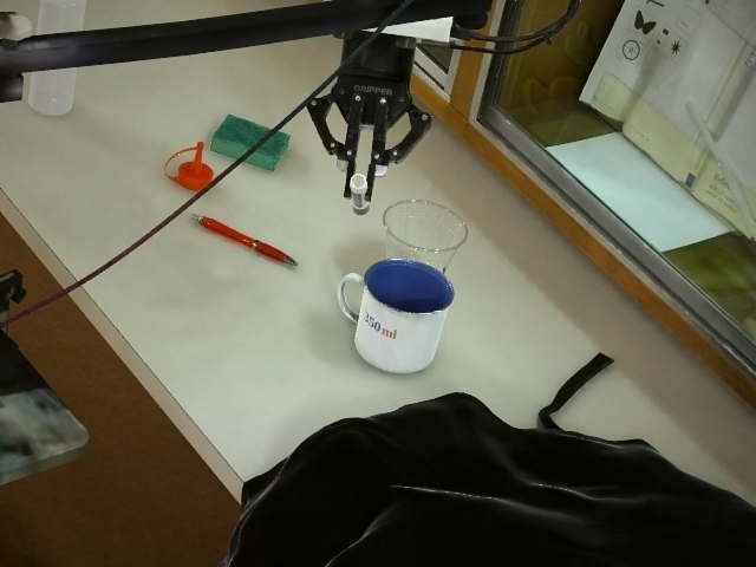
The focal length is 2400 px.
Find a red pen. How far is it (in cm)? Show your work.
Pixel: (208, 223)
Endpoints: (190, 215), (297, 265)
Span in the image = √((297 - 190)² + (265 - 215)²) = 118 px
Physical span ≈ 14.0 cm
Depth = focal length · physical span / span in the image = 2400 · 14.0 / 118 = 284.7 cm
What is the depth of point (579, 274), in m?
2.782
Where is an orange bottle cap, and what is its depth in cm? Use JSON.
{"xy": [194, 174], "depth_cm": 277.3}
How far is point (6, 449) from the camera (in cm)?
224.6
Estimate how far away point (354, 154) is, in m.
2.464
